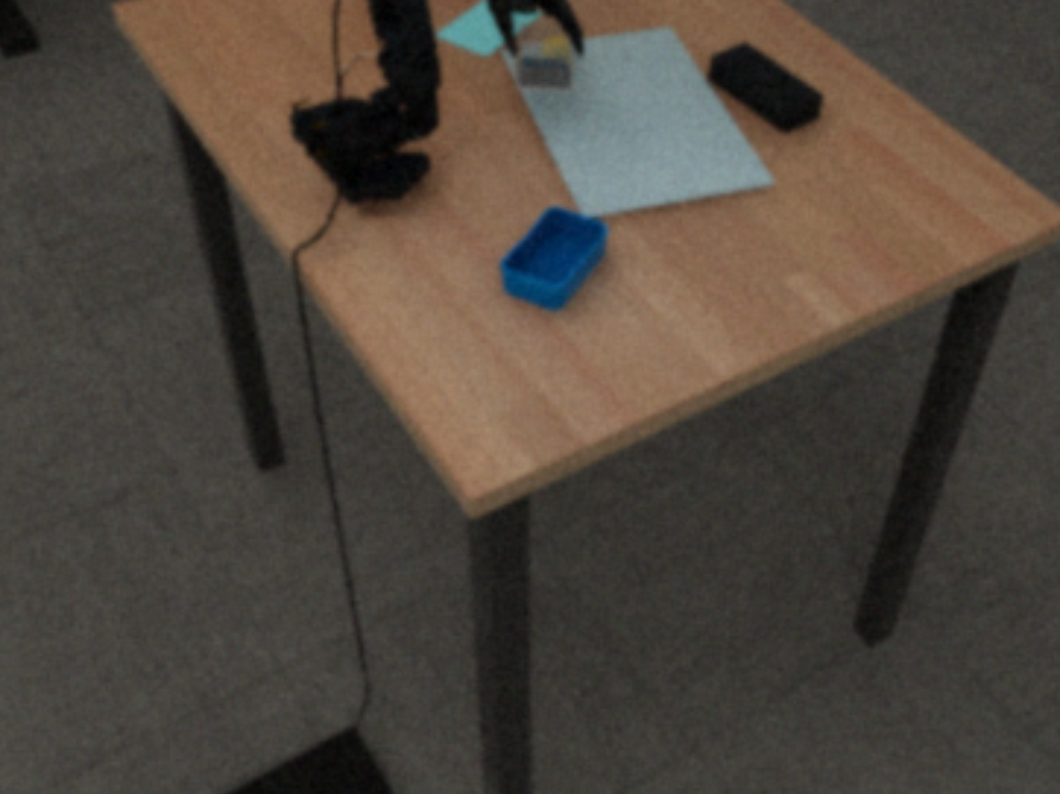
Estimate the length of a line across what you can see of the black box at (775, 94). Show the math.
Actual size ≈ 12.8 cm
Endpoints: (717, 53), (813, 121)
Apparent size = √((813 - 717)² + (121 - 53)²) = 118 px
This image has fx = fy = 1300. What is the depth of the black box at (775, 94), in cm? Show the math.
Depth = focal length × actual size / apparent size = 1300 × 12.8 / 118 = 141.0 cm
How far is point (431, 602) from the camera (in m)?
1.78
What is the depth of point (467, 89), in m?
1.35
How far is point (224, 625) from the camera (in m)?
1.74
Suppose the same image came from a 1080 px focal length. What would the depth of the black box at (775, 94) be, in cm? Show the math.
Depth = focal length × actual size / apparent size = 1080 × 12.8 / 118 = 117.2 cm
